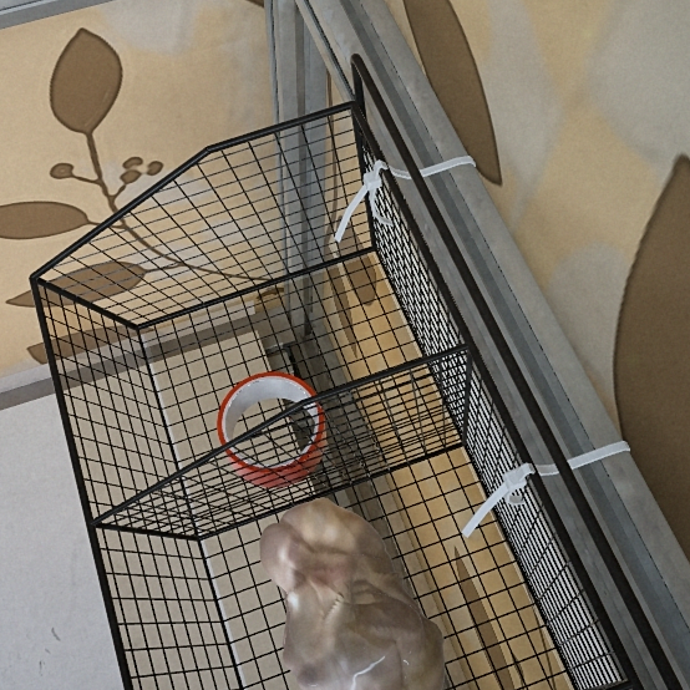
pixel (323, 148) range from camera ... 24 in.
the plastic bag @ (331, 652) camera depth ... 13 in.
pixel (453, 100) observed depth ... 14 in.
estimated 3D distance, the plastic bag @ (331, 652) to pixel (453, 100) ... 9 in.
